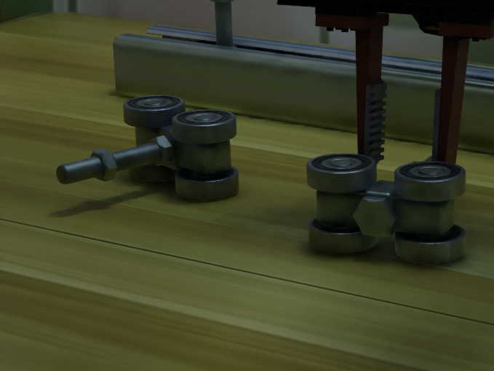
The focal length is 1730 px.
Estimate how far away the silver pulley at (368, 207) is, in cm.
85.9
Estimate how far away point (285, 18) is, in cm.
133.0
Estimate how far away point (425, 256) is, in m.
0.833
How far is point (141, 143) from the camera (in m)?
0.975
